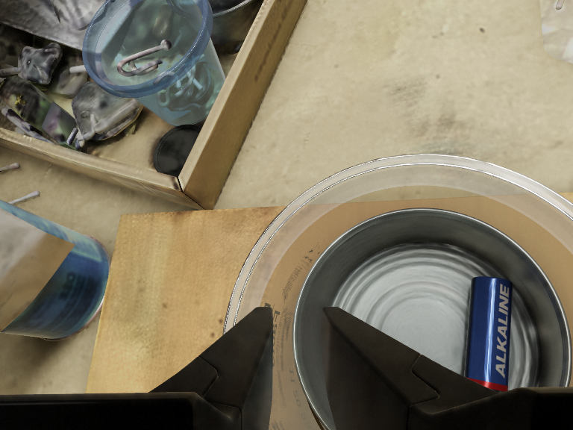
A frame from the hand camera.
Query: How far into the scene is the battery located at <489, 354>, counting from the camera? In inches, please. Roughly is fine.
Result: 6 in
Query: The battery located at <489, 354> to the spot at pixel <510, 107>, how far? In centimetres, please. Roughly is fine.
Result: 14 cm
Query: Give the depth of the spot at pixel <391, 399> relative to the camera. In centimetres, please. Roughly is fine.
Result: 6 cm
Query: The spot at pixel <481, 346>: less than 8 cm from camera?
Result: no
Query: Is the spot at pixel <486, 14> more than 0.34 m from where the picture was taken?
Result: no
